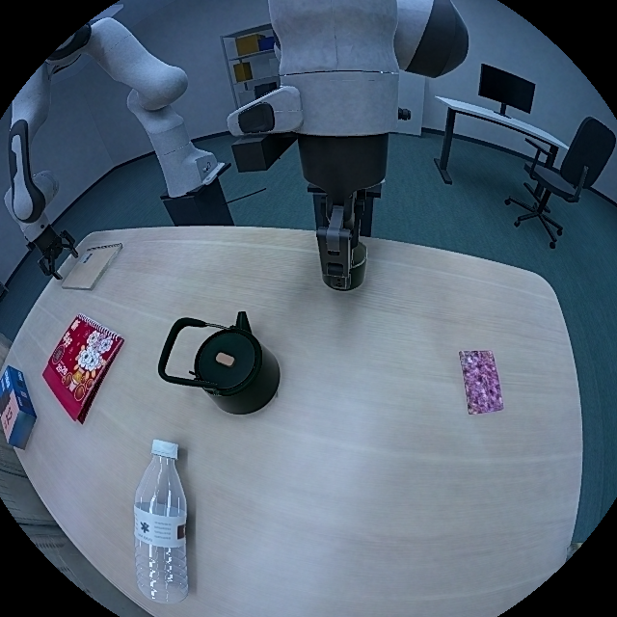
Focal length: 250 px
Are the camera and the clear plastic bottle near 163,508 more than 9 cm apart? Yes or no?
yes
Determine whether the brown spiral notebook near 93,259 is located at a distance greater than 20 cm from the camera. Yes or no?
yes
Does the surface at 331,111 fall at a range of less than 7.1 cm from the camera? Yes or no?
no
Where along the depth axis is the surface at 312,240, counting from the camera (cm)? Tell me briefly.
The surface at 312,240 sits 43.2 cm from the camera.
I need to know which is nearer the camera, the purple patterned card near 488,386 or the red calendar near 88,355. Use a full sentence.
When the purple patterned card near 488,386 and the red calendar near 88,355 are compared by distance to the camera, the closer is the purple patterned card.
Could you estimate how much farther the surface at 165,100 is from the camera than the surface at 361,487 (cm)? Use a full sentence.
Compared with the surface at 361,487, the surface at 165,100 is farther from the lens by 17.6 cm.
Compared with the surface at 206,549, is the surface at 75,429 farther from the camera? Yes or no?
yes
